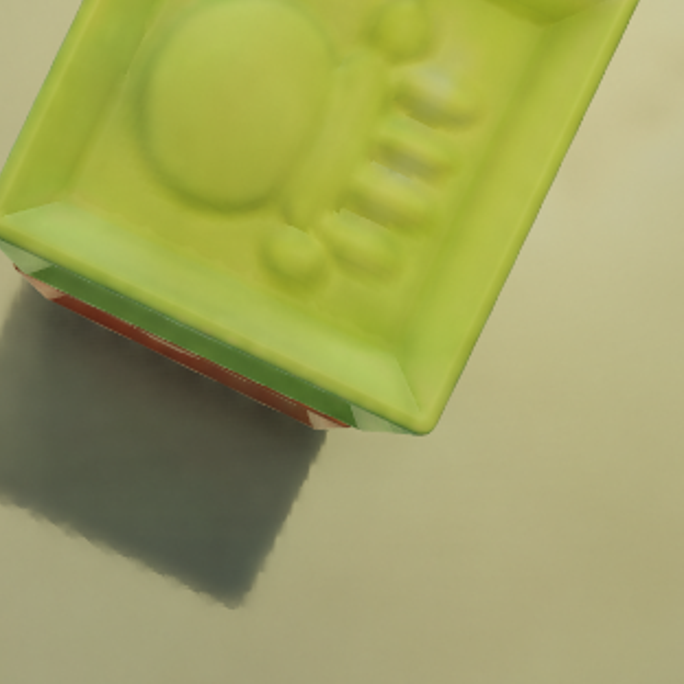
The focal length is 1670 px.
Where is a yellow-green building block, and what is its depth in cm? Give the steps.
Location: (373, 222)
Edges: (78, 7), (533, 223)
Span in the image = √((533 − 78)² + (223 − 7)²) = 504 px
True span ≈ 5.4 cm
Depth = focal length × true span / span in the image = 1670 × 5.4 / 504 = 17.9 cm
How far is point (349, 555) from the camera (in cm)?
29.1
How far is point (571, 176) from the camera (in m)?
0.287
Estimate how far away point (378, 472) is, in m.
0.290
